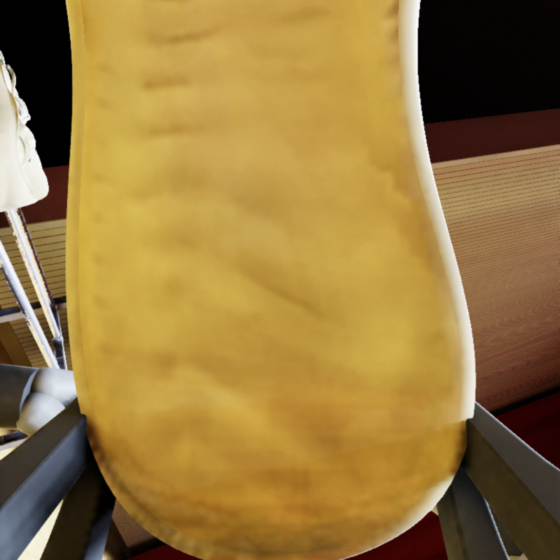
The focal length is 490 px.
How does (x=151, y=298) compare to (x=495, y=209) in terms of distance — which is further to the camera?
(x=495, y=209)

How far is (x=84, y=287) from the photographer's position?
0.092 meters

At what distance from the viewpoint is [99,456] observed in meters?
0.087

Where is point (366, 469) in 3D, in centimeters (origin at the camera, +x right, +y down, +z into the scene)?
(1.5, 3.3, 8.5)

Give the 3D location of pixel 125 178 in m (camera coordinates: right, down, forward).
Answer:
(-0.031, -0.020, 0.097)

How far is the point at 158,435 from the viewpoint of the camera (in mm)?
87

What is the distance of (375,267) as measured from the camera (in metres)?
0.094

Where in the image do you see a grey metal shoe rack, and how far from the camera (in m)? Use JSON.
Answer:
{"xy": [19, 312], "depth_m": 0.752}

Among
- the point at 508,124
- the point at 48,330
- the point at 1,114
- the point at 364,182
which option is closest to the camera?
the point at 364,182

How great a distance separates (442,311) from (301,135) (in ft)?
0.149

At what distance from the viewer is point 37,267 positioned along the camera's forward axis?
2.293ft

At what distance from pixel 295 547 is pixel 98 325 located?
0.053 metres

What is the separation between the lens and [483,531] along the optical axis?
0.299 feet

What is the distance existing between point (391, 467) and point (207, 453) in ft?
0.106

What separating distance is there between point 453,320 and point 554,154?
177.7 centimetres

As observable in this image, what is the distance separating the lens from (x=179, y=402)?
8.8 cm

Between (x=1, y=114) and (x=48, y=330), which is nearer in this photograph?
(x=1, y=114)

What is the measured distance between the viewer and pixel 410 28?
0.360ft
